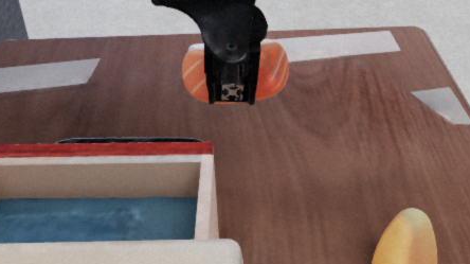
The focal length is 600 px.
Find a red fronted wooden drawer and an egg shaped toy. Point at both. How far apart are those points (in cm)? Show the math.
Red fronted wooden drawer: at (141, 172), depth ~ 28.3 cm
Egg shaped toy: at (404, 244), depth ~ 30.4 cm
Gap across the image ~ 13.5 cm
Depth gap = 30.4 - 28.3 = 2.1 cm
Total distance = sqrt(gap across the image**2 + depth gap**2) = sqrt(13.5**2 + 2.1**2) = 13.7 cm
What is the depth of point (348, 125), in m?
0.44
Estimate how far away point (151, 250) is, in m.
0.22
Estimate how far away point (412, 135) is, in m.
0.43
